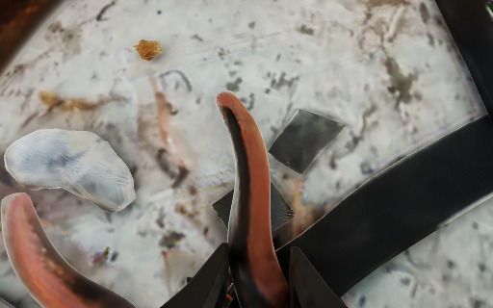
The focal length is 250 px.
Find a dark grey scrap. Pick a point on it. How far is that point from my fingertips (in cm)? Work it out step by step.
Where the fingertips would meet: at (259, 256), depth ~ 10.7 cm
Dark grey scrap: at (298, 135), depth ~ 15.2 cm
Ahead = object depth - fingertip depth = 15.2 - 10.7 = 4.5 cm
Right of the fingertips ~ 2.6 cm
Down from the fingertips ~ -5.4 cm
Straight-line distance = sqrt(ahead**2 + right**2 + down**2) = sqrt(4.5**2 + 2.6**2 + (-5.4)**2) = 7.5 cm
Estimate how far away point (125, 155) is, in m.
0.155
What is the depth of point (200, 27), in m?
0.178
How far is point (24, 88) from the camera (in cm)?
16.7
